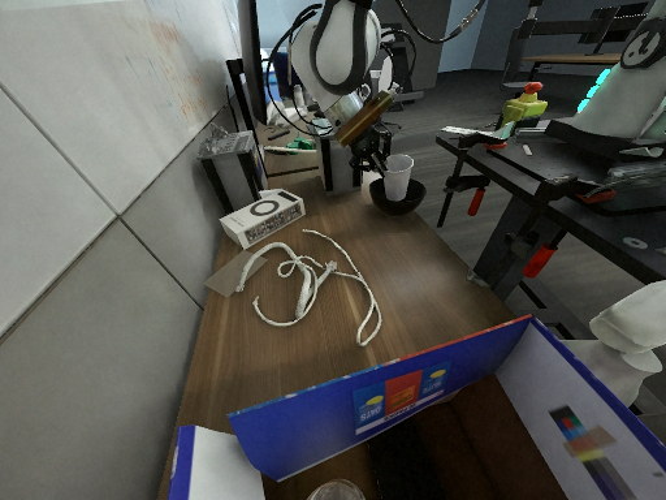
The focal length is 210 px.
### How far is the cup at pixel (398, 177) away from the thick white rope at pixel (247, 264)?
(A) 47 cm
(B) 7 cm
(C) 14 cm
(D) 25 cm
A

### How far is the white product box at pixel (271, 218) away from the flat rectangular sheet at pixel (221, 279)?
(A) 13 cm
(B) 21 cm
B

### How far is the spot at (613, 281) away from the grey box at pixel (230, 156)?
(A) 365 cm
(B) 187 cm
B

